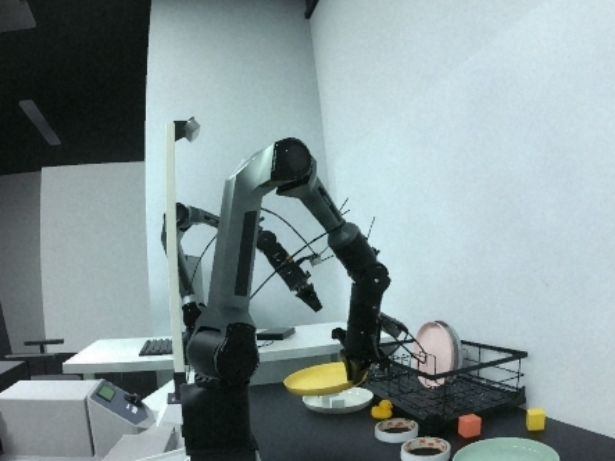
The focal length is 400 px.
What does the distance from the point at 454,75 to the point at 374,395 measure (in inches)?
36.31

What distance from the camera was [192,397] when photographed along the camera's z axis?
0.454 metres

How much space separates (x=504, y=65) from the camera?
0.876 meters

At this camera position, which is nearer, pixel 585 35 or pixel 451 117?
pixel 585 35

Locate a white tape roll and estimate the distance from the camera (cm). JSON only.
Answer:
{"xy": [432, 442], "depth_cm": 66.8}

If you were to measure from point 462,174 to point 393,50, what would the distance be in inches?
23.49

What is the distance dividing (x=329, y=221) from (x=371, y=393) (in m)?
0.587

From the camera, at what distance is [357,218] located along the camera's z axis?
1.798m

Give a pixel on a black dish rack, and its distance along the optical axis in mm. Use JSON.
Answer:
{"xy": [410, 370], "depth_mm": 829}

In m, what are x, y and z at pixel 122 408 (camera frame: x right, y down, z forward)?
(-0.354, 0.346, 0.670)

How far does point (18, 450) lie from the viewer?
54.8cm

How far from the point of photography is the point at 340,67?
6.110 ft

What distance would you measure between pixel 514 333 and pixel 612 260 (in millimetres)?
341

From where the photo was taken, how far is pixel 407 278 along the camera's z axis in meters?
1.401

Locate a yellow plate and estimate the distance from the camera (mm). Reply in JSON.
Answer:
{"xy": [326, 378], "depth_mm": 862}

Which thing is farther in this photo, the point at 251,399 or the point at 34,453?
the point at 251,399

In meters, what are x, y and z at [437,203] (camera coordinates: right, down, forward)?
(0.406, -0.086, 1.212)

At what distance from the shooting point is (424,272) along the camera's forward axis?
51.12 inches

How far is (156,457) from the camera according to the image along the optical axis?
20.19 inches

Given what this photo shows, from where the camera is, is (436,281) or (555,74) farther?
(436,281)
